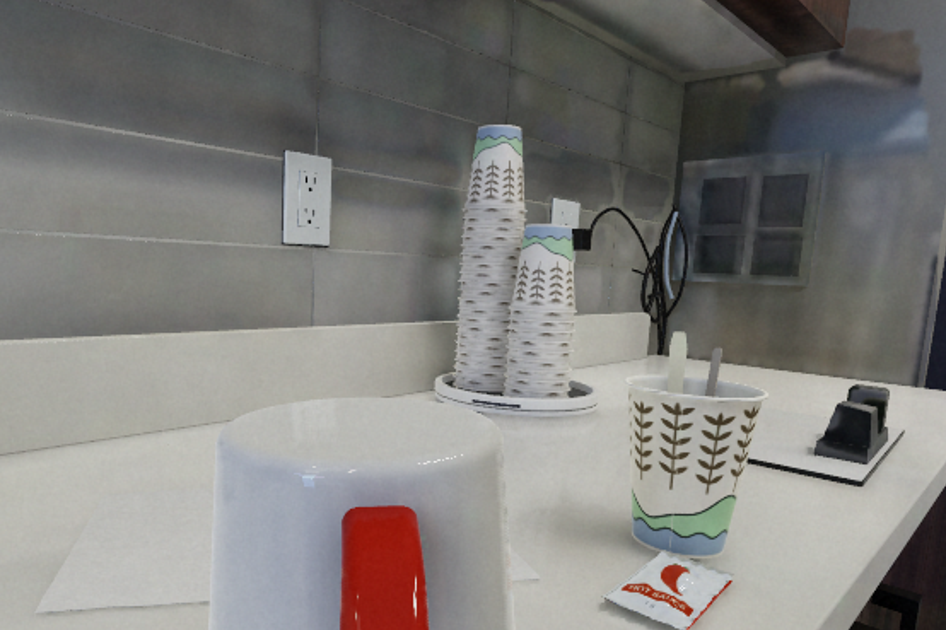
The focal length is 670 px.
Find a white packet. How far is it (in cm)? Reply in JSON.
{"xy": [666, 598], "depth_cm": 37.3}
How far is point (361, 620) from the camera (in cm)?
12.4
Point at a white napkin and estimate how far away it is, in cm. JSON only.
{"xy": [127, 560], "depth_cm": 40.8}
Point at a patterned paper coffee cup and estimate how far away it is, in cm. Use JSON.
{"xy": [702, 485], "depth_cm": 43.6}
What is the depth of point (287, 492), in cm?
15.0
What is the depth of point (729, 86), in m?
1.483
